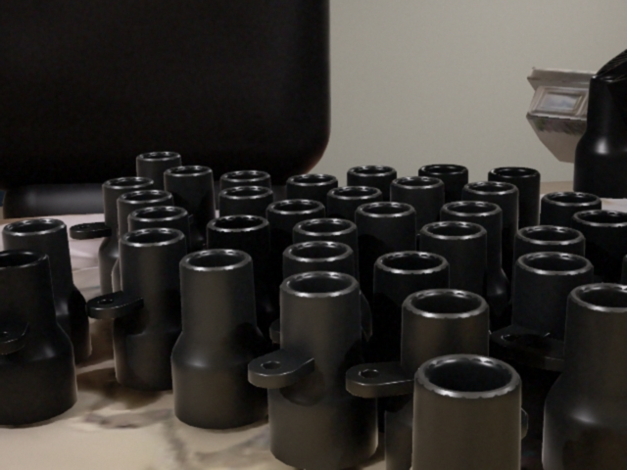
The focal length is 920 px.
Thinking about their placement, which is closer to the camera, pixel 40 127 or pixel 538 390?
pixel 538 390

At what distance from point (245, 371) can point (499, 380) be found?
83mm

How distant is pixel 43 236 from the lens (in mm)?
264

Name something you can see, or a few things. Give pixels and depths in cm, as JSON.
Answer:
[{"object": "black stepped cylinder", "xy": [217, 370], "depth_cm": 22.8}]

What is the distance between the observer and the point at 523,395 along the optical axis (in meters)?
0.22

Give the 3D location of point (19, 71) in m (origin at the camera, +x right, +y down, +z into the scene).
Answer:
(-0.165, -0.091, 0.513)

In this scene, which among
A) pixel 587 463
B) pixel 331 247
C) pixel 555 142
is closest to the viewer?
pixel 587 463

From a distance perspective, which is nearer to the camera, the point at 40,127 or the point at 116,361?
the point at 116,361

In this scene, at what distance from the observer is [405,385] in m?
0.20

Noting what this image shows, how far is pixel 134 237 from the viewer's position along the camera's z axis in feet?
0.85

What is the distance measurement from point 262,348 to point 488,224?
0.08 m

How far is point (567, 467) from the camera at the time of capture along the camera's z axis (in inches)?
7.86

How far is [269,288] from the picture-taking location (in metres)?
0.27

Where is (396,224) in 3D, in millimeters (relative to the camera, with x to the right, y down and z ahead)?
(25, -3, 273)

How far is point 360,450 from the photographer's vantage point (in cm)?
21.3

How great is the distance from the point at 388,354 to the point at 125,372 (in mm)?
78

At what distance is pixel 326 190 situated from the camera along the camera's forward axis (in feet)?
1.05
